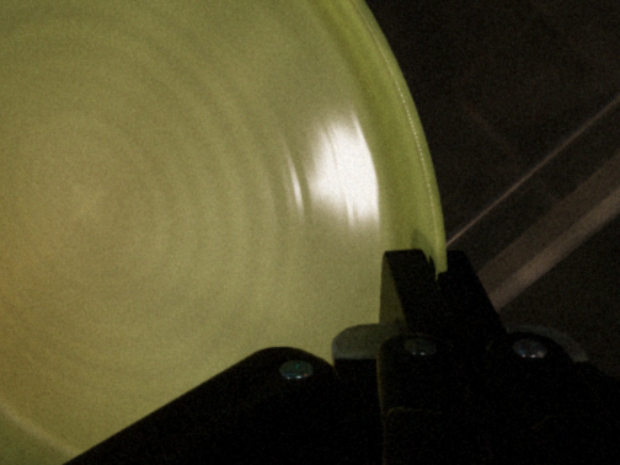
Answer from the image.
What depth does the camera see pixel (117,278) at? Answer: About 0.214 meters
Work out which of pixel (99,417) and pixel (213,162) is closer to the camera. Answer: Pixel (213,162)
Quick one: depth of pixel (135,210)? Answer: About 0.204 meters
